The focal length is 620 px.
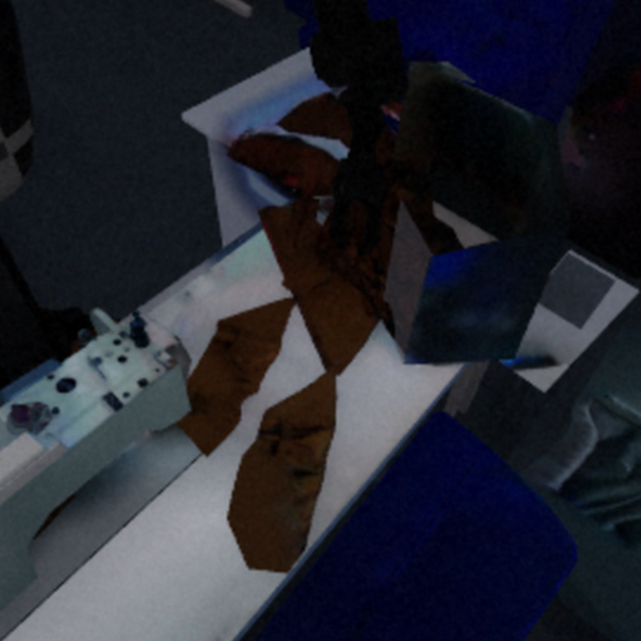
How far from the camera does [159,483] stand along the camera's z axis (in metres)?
0.966

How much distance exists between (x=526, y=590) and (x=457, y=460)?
25.5 centimetres

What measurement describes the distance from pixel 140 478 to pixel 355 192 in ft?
1.775

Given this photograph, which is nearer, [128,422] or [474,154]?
[128,422]

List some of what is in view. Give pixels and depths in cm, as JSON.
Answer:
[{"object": "blue bin", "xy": [436, 521], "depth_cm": 102.0}, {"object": "folded board screen", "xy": [526, 206], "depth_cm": 119.9}]

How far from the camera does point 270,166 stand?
1.346 m

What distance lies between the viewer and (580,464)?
1.242m

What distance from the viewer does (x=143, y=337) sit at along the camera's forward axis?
85.0cm

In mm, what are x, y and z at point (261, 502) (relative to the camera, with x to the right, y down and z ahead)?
(-81, 279, 934)

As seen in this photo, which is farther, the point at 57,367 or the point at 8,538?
the point at 57,367

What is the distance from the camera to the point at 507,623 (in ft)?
2.994

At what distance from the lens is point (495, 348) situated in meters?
1.088

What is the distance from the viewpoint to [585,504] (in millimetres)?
1190

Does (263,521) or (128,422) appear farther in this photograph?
(263,521)

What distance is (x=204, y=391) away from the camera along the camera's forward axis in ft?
3.497

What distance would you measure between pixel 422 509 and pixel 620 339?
710mm

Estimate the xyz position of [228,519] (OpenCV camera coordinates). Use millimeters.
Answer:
(-129, 300, 927)

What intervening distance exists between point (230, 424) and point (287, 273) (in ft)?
1.128
